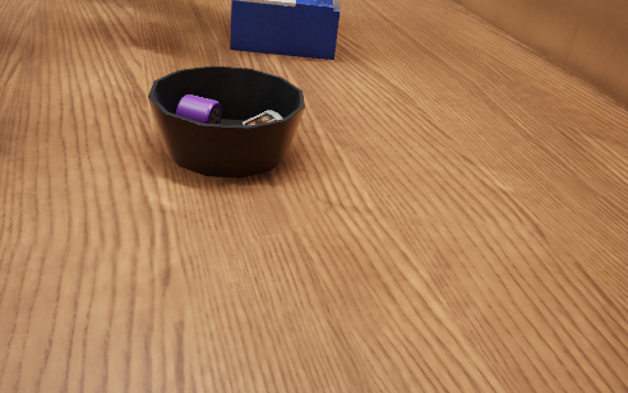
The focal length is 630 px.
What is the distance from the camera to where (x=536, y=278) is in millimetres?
424

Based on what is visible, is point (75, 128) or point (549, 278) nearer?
point (549, 278)

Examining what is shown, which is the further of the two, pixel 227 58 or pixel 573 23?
pixel 573 23

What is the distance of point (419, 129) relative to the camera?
612mm

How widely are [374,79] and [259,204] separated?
0.306 metres

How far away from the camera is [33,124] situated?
1.770 feet

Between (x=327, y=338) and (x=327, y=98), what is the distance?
350mm

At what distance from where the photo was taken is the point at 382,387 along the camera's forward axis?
1.080 feet

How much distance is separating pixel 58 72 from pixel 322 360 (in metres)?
0.456

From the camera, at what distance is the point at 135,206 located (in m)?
0.450

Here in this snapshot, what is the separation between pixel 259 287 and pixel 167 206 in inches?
4.33

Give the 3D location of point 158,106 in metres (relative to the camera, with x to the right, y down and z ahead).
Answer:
(-0.118, -0.068, 0.477)

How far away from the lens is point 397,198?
1.627ft

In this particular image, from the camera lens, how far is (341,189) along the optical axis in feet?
1.637

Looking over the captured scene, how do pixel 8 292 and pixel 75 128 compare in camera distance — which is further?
pixel 75 128

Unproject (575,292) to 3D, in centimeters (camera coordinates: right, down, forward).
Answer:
(17.4, 6.4, 41.5)

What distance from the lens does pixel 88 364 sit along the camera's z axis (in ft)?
1.058

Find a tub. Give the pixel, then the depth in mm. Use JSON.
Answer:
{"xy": [267, 149], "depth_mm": 490}
